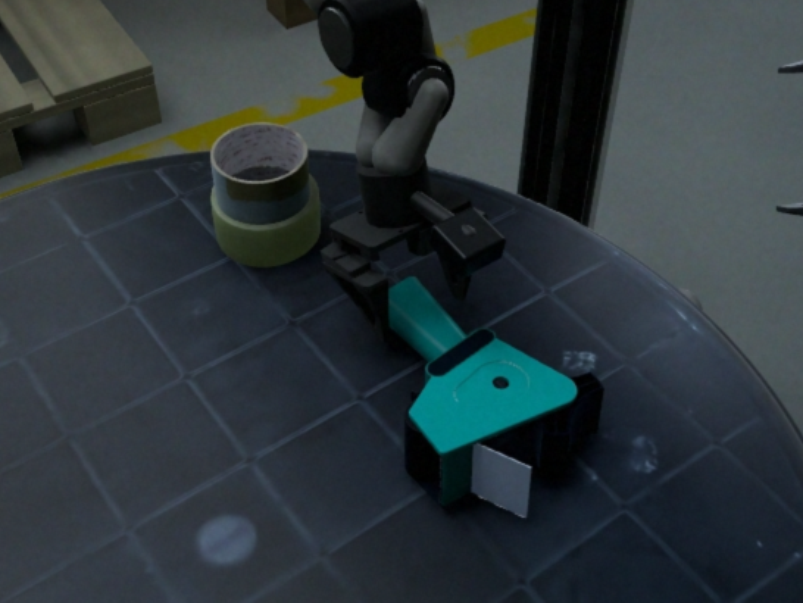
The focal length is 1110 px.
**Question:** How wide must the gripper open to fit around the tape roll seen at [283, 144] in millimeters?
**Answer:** 83

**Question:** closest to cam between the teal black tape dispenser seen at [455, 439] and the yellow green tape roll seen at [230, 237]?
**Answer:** teal black tape dispenser

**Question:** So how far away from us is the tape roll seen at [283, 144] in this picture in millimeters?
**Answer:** 1018

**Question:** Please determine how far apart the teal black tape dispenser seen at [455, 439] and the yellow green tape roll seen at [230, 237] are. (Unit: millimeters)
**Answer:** 318

